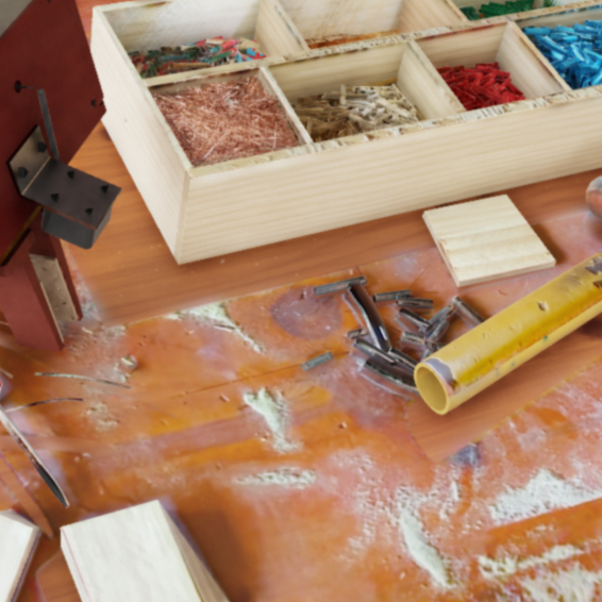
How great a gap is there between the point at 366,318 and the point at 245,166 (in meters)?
0.101

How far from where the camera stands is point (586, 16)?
78.5cm

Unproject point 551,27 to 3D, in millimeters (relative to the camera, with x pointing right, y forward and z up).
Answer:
(149, 777, 163)

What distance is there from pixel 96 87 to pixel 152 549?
8.37 inches

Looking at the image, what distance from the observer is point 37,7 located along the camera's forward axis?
0.534 meters

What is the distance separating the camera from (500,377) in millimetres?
634

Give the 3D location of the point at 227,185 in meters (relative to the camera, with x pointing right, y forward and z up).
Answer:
(-0.037, 0.637, 0.058)

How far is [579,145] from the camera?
2.463 feet

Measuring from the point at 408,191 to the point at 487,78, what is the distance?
98 millimetres

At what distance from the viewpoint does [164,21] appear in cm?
72.3

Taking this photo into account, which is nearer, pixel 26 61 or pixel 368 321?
pixel 26 61

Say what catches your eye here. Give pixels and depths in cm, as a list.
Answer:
- light wood block [139,588]: 52.1 cm

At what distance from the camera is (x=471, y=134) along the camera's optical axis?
0.698m

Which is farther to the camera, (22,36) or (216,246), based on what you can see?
(216,246)

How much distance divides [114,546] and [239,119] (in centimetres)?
23.8

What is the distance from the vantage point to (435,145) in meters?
0.690

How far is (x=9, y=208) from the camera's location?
527 millimetres

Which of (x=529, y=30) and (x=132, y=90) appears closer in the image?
(x=132, y=90)
